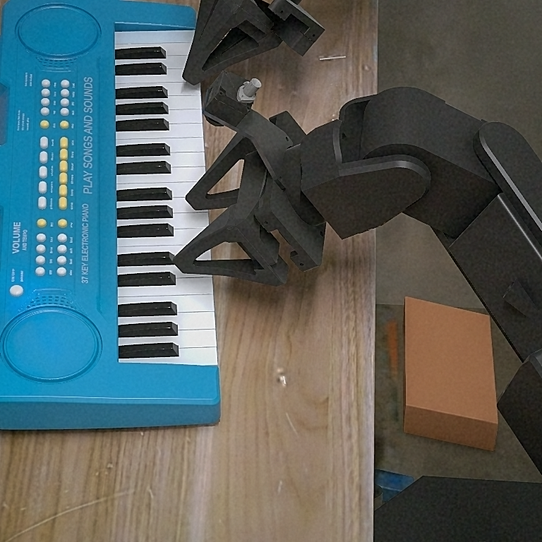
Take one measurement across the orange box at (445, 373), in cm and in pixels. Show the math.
True size ≈ 12.1 cm
Opposite edges: (403, 374), (493, 373)
Apparent size = √((493 - 403)² + (374 - 373)²) = 90 px
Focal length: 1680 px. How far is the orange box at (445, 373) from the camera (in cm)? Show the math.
Depth = focal length · true size / apparent size = 1680 · 12.1 / 90 = 225.9 cm
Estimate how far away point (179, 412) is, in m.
1.132
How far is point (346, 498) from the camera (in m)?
1.105
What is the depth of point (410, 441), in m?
2.244
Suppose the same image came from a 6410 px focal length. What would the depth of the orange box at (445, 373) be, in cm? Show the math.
Depth = focal length · true size / apparent size = 6410 · 12.1 / 90 = 861.8 cm
